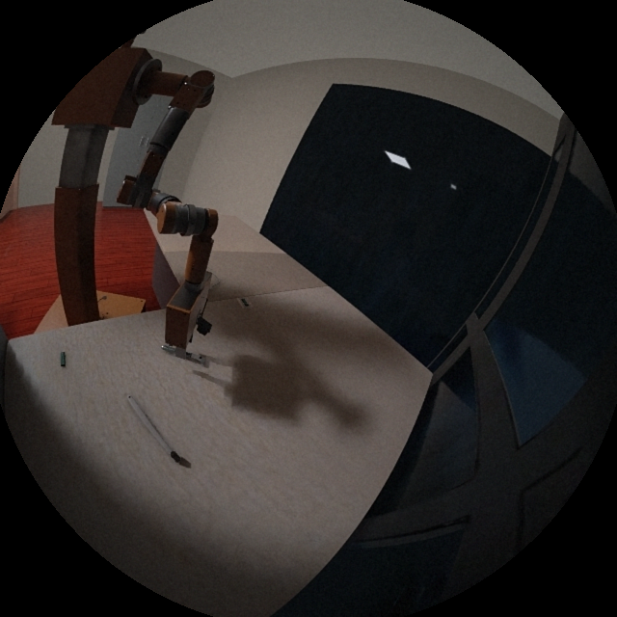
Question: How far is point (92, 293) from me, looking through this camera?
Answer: approx. 62.5cm

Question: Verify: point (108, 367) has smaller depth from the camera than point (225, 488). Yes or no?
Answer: no

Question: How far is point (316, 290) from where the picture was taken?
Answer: approx. 114.2cm

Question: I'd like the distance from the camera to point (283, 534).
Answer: approx. 24.3cm

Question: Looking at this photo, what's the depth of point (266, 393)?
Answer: approx. 50.8cm

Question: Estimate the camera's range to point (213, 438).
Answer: approx. 35.6cm

